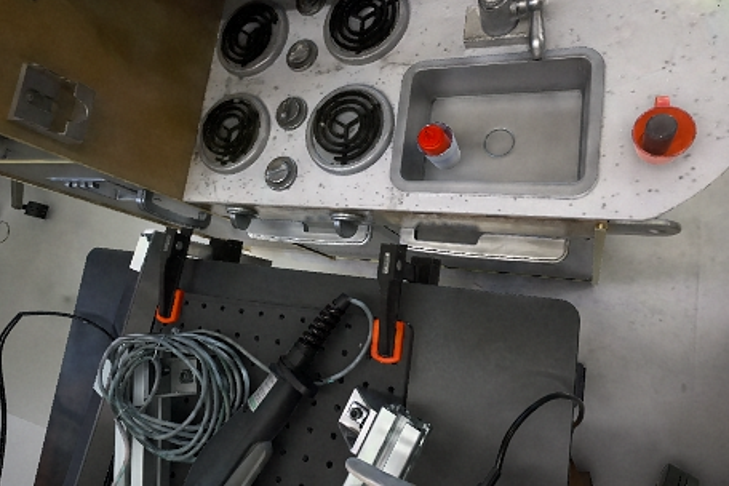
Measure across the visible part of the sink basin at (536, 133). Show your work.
True size ≈ 25.0 cm
Edges: (396, 117), (600, 122)
Size in the image = √((600 - 396)² + (122 - 117)²) = 204 px
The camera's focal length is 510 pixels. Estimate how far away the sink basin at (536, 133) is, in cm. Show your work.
Depth = focal length · true size / size in the image = 510 · 25.0 / 204 = 62.5 cm
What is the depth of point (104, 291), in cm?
64.6
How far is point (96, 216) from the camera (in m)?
1.719
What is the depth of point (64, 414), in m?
0.629
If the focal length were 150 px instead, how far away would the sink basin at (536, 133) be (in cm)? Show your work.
Depth = focal length · true size / size in the image = 150 · 25.0 / 204 = 18.4 cm
